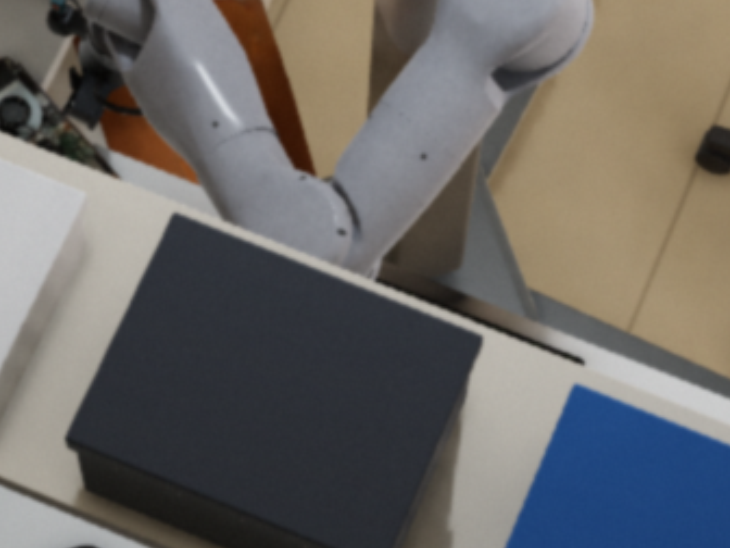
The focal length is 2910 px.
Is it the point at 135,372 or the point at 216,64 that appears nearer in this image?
the point at 135,372

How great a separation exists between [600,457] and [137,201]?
0.440 metres

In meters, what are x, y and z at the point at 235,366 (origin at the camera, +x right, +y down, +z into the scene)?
(-0.094, 0.067, 2.107)

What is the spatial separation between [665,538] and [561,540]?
0.075 m

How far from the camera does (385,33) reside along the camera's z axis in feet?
10.100

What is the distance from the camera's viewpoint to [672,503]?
82.60 inches

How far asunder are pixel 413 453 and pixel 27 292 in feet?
1.039

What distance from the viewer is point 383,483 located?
207.7cm

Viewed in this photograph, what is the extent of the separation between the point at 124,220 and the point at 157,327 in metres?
0.195

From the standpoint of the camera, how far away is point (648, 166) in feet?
12.766

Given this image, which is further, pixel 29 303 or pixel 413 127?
pixel 413 127

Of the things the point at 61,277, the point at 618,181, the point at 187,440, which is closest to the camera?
the point at 187,440

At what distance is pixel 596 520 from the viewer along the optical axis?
2.092m

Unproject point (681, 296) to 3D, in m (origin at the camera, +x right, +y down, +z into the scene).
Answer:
(0.415, 0.030, 3.824)

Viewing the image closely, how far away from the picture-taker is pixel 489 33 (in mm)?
2542

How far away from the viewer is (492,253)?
367.6 centimetres

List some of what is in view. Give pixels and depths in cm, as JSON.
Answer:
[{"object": "storage box", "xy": [192, 394], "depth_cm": 209.8}]

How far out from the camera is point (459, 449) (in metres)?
2.228
